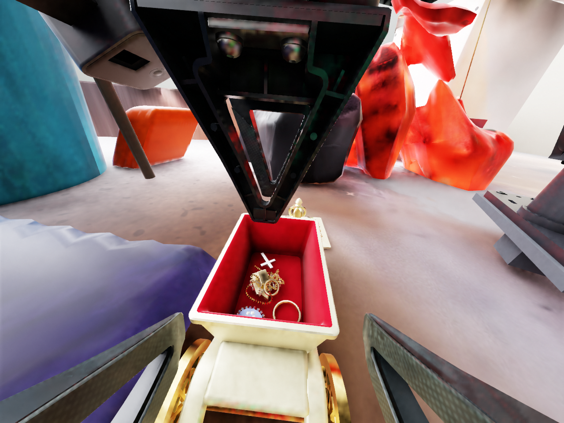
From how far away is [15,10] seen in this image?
0.243 metres

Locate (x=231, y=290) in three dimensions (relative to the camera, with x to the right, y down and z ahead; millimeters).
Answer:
(-33, 53, 112)

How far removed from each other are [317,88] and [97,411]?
160mm

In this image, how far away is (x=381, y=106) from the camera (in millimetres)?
416

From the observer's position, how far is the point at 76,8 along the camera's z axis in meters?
0.064

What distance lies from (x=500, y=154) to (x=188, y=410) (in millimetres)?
750

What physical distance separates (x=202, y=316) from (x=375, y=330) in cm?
7.3

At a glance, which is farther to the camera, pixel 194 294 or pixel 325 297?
pixel 194 294

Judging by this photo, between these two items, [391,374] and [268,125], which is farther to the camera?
[268,125]

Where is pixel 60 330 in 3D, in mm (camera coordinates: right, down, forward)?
(-116, 62, 87)

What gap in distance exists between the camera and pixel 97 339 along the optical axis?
0.084m

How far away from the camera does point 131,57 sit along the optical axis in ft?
0.345

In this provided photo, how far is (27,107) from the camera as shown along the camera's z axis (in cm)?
26.9

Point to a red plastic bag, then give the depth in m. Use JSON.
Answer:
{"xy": [442, 121], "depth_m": 0.443}

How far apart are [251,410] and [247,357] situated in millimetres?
19

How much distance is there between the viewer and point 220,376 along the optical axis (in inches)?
3.26

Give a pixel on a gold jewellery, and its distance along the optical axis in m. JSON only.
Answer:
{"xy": [265, 282], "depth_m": 0.121}

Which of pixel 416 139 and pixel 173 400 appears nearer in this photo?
pixel 173 400

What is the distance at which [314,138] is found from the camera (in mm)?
64
